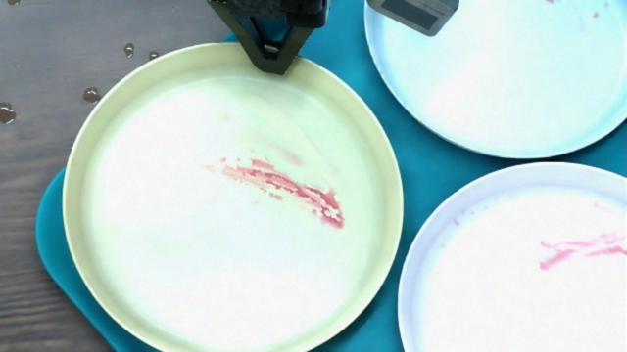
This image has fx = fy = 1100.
Q: Camera-to-pale yellow plate located at (247, 176) range, in meters?
A: about 0.617m
Q: How much distance lies between pixel (355, 194) and the pale yellow plate located at (247, 176), point to point, in meters?
A: about 0.062m
Q: What's the range from the camera to pixel (274, 68), in meters?
A: about 0.624m
Q: How far off is pixel (23, 95) from whoever took this picture, in meters?
A: about 0.676m
Q: What is the direct line distance between pixel (274, 68) and pixel (545, 172), in meters?
A: about 0.173m
Q: the depth at pixel (229, 209), in meters?
A: about 0.610m
Q: How far from the camera would you say pixel (609, 323) is, in meters?
A: about 0.624m
